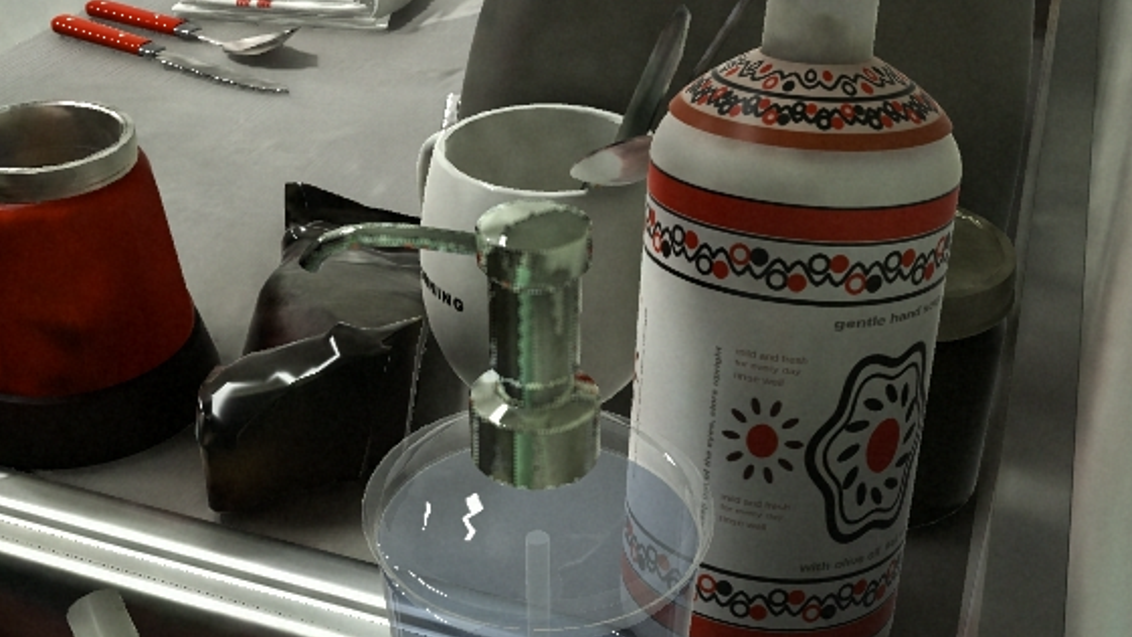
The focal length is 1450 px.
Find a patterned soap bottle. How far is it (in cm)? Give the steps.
Location: (773, 308)
Opposite edges: (642, 261), (944, 283)
Apparent size = sqrt((944 - 642)^2 + (283 - 261)^2) = 303 px
Actual size: about 8.7 cm
Depth = focal length * actual size / apparent size = 1450 * 8.7 / 303 = 41.6 cm
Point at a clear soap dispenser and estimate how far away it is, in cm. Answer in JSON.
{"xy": [548, 625], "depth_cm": 32.3}
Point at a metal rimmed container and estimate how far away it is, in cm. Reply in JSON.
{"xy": [47, 160], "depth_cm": 59.5}
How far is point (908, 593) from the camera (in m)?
0.506
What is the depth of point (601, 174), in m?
0.497
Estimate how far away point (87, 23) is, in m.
0.992
